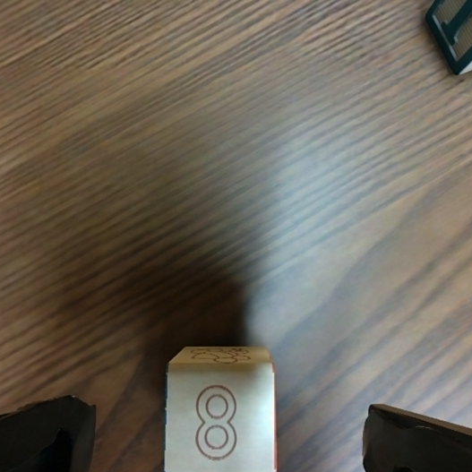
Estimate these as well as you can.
1. does the gripper's pointing line pass within 5 centimetres of the point at (296,66)
Return a boolean.
False
2. What is the lateral distance, with direction, from the gripper tips to the alphabet block at (216,431)?
Left: 0.4 centimetres.
3. how much do we translate the arm in the plane perpendicular to the gripper's axis to target the point at (355,3)
Right: 5.2 centimetres and up: 13.9 centimetres.
